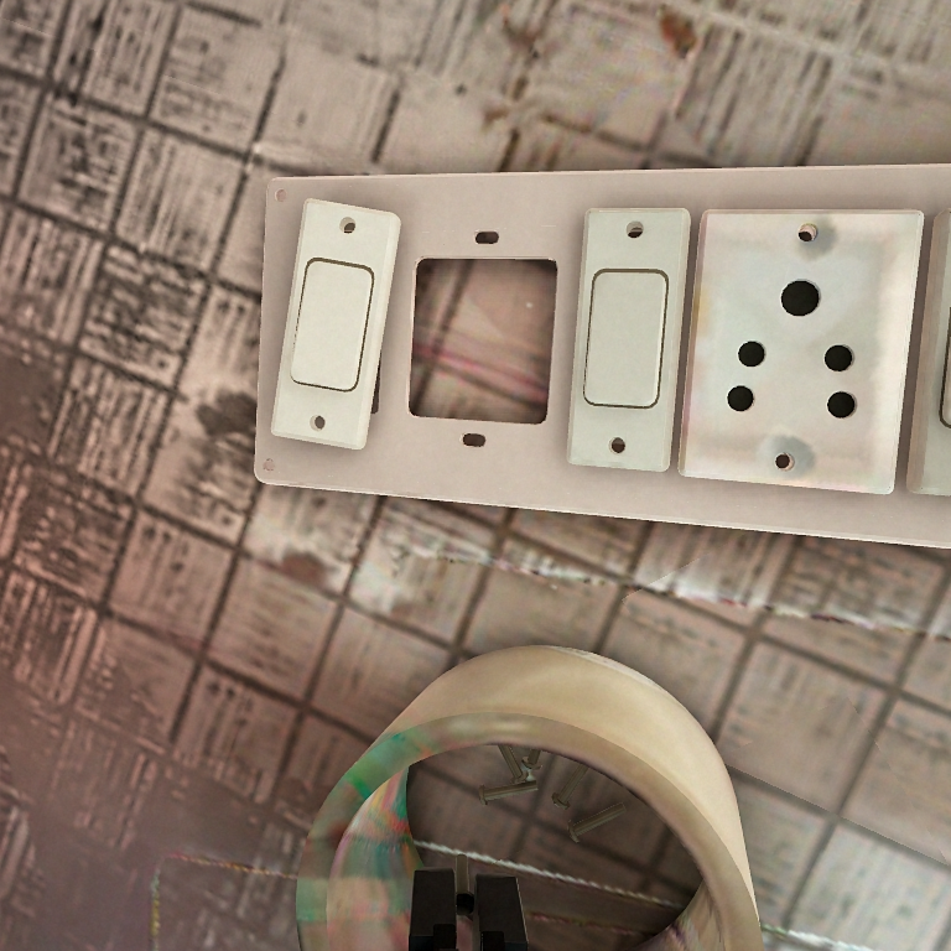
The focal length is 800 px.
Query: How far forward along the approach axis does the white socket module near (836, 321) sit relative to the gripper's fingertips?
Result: Looks like 17 millimetres.
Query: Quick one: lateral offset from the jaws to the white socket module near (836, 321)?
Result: 77 millimetres to the right.
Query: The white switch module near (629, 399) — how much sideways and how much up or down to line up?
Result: You'd go 37 millimetres to the right and 99 millimetres up.
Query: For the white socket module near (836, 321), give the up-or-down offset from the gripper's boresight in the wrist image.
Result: It's 115 millimetres up.
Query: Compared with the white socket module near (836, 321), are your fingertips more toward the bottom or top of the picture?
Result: The fingertips are nearer the bottom of the picture than the white socket module near (836, 321).
